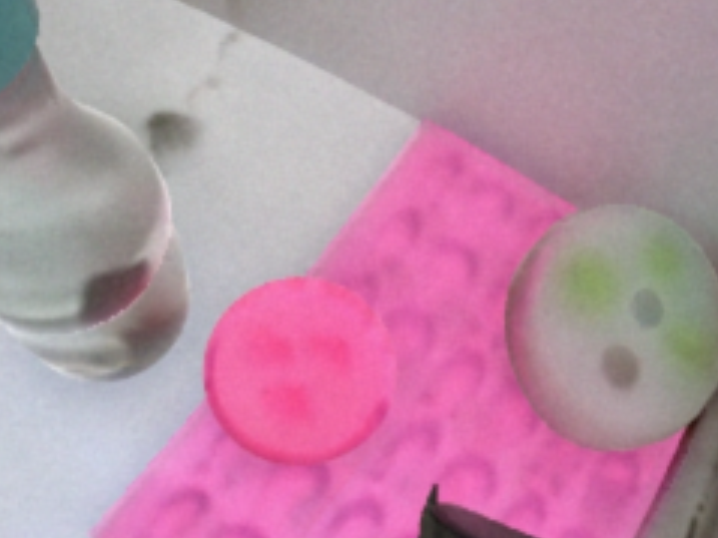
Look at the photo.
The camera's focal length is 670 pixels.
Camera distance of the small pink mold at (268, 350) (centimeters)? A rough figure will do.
It's about 19 cm away.

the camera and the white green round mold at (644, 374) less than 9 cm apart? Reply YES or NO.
NO

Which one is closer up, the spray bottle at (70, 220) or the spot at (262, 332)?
The spray bottle at (70, 220), it seems.

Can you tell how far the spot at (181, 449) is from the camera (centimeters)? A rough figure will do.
Estimated at 18 cm.

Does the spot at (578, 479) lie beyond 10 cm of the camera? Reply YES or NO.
YES

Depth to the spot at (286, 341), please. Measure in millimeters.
It's roughly 189 mm from the lens.

